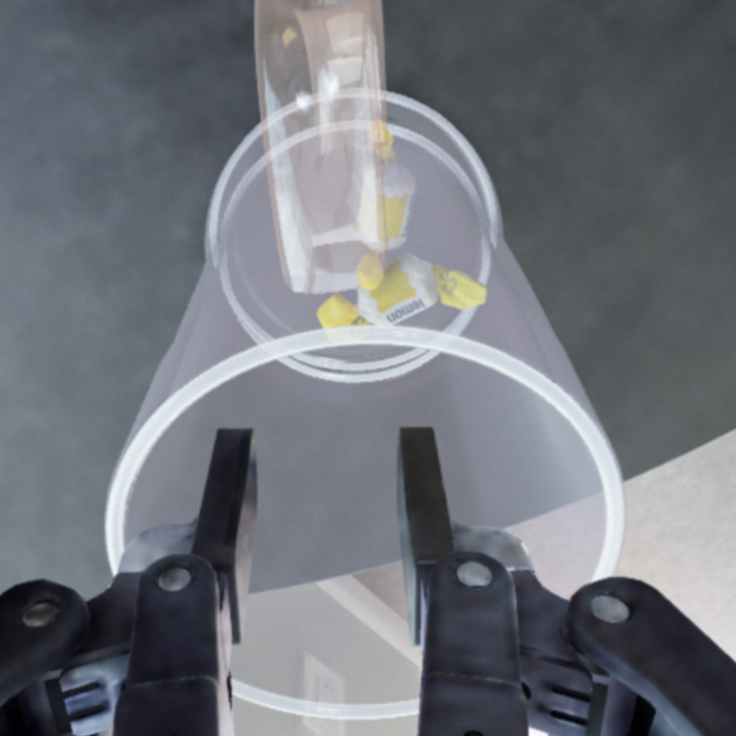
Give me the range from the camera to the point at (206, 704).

8.9cm

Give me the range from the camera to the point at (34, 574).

33.7cm

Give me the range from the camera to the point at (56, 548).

33.0cm

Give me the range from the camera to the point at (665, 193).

25.9cm

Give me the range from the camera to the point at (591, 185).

25.7cm

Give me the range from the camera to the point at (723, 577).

136.9cm

